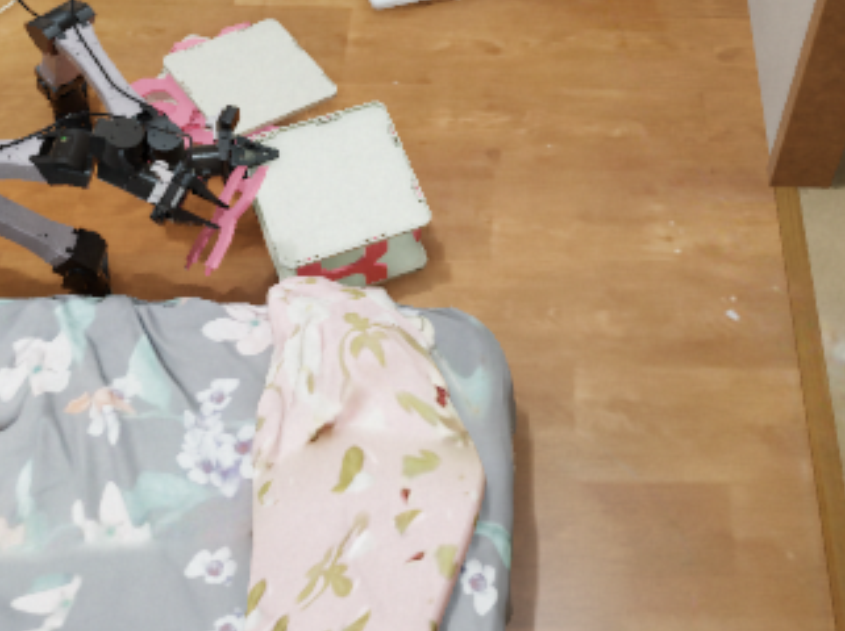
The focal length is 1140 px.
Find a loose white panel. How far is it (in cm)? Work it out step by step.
Position in the image: (248, 56)
Edges: (192, 101), (307, 53)
Span in the image = √((307 - 192)² + (101 - 53)²) = 125 px
True span ≈ 26.9 cm
Depth = focal length · true span / span in the image = 1140 · 26.9 / 125 = 245.3 cm
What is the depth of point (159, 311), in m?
1.796
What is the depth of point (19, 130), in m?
2.322
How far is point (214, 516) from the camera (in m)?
1.590
